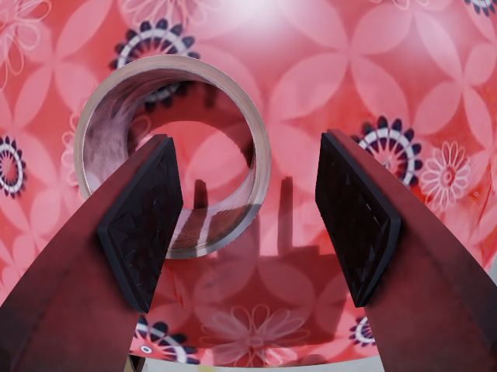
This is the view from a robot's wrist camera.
Tell me the horizontal and vertical moves to align the end effector with the beige tape roll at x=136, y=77. [centimeters] No need to be exact. Digits only. Count left and up as positive. Answer: [5, 3]
Tell me the horizontal and vertical moves to align the end effector with the surface at x=206, y=265. [centimeters] No need to be exact. Digits only. Use signs: + is left and up. Answer: [3, -9]
lateral offset of the surface at x=229, y=146 from the gripper fingers? [centimeters] No need to be exact. Digits only. Count left as positive. Answer: 1
The surface at x=315, y=162: nearer than 5cm to the end effector's fingertips? Answer: no
